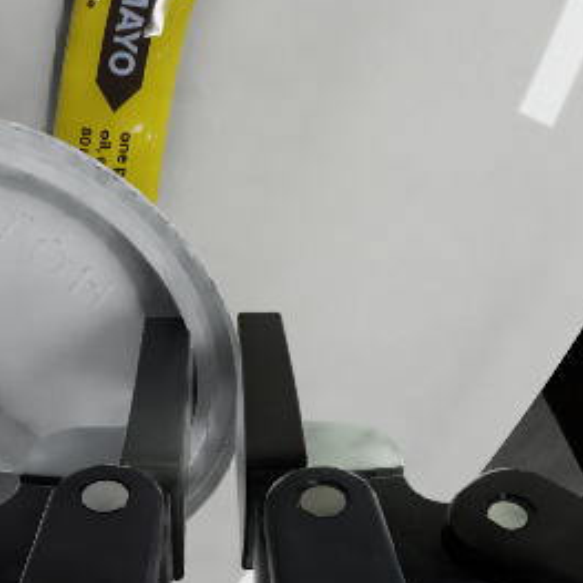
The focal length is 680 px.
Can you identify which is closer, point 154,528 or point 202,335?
point 154,528

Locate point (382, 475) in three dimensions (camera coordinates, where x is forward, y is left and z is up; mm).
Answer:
(79, -11, -22)

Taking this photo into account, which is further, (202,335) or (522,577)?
(202,335)

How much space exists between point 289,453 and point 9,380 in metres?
0.065

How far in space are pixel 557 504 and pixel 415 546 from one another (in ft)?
0.050

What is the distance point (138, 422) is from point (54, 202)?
42 millimetres

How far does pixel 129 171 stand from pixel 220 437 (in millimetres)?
73

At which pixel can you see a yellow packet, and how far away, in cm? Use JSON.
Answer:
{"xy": [114, 65], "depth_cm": 14.3}

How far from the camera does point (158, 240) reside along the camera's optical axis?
0.095 m

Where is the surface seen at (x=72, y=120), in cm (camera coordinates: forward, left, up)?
(14.8, 5.1, 3.9)

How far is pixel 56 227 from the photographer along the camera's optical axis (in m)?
0.104

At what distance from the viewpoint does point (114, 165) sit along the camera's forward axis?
15.5 cm

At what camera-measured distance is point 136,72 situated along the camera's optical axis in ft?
0.474

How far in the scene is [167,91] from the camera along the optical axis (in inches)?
5.90

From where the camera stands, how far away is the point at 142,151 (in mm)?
155

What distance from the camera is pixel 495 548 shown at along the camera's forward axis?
61 millimetres

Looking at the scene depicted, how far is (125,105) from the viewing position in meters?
0.148
